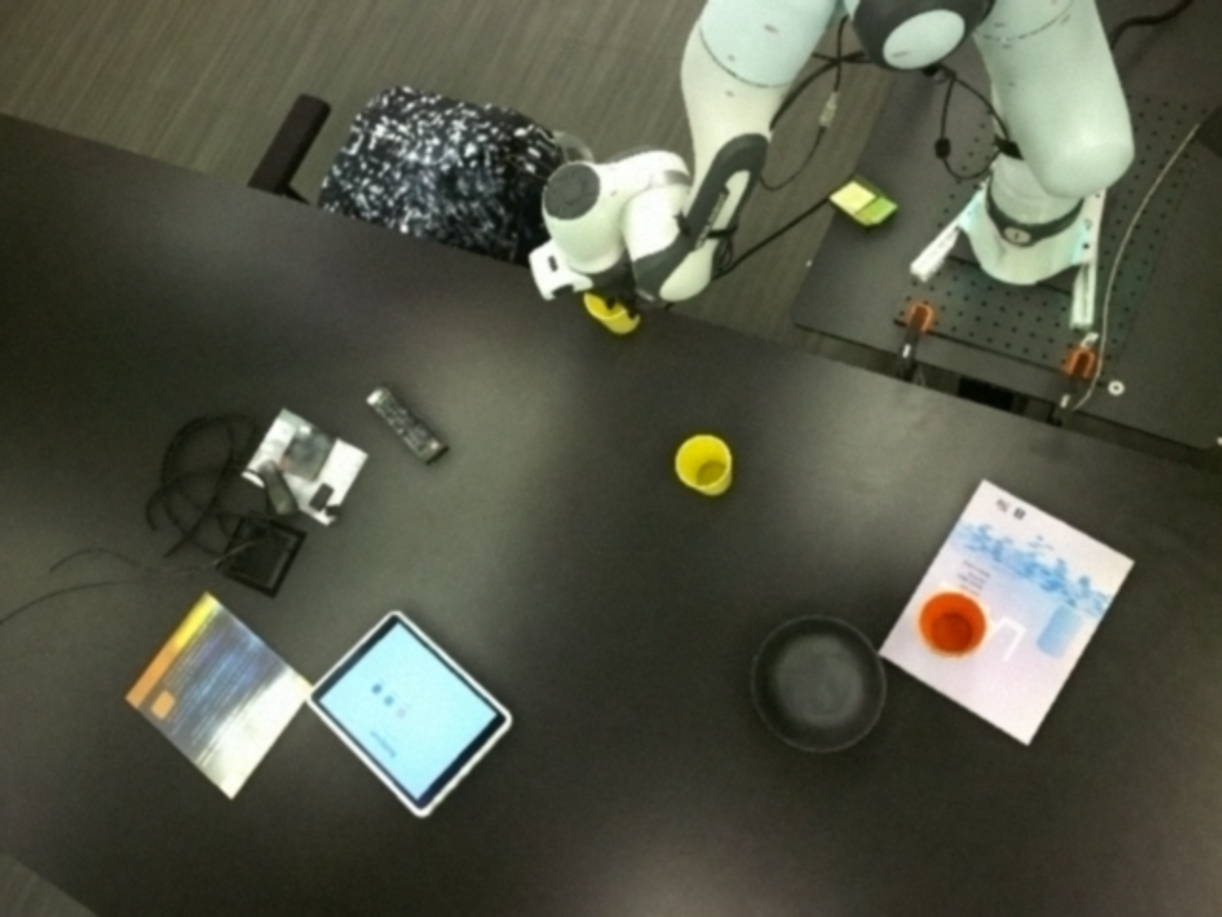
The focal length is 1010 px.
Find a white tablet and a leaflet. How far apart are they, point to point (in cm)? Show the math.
White tablet: at (384, 690), depth: about 147.7 cm
Leaflet: at (218, 719), depth: about 159.3 cm
Difference in the image plane: about 29.8 cm
Depth difference = 159.3 - 147.7 = 11.6 cm
Distance = sqrt(difference in the image plane^2 + depth difference^2) = sqrt(29.8^2 + 11.6^2) = 32.0 cm
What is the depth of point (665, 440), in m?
1.538
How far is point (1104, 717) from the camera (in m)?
1.272
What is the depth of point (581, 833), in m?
1.399
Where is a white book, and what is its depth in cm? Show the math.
Location: (1047, 562)
Opposite edges: (952, 699), (1059, 519)
Size in the image = sqrt((1059 - 952)^2 + (699 - 519)^2) = 209 px
Physical size: about 27.8 cm
Distance = focal length * physical size / size in the image = 1010 * 27.8 / 209 = 134.3 cm
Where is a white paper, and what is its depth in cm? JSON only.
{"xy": [340, 457], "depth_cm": 167.8}
